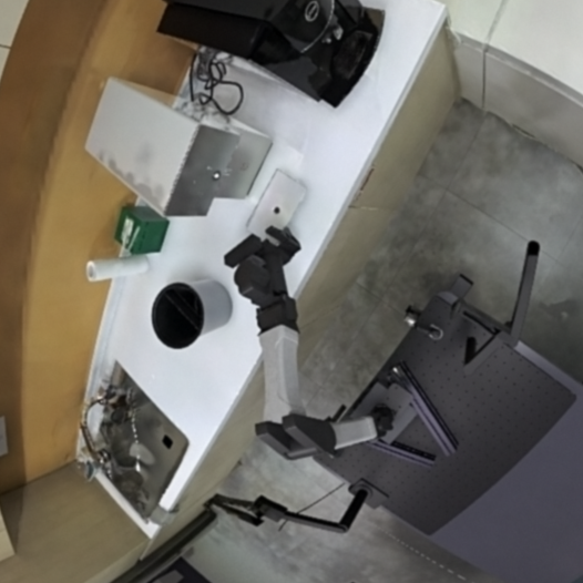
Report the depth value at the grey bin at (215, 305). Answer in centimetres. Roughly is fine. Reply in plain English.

The distance between the lens and the grey bin at (215, 305) is 99 cm.

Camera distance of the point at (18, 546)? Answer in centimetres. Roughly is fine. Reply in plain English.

The camera sees the point at (18, 546) at a depth of 118 cm.

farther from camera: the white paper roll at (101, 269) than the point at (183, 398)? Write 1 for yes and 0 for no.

0

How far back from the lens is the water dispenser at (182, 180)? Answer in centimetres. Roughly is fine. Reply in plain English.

The distance from the camera to the water dispenser at (182, 180) is 61 cm.

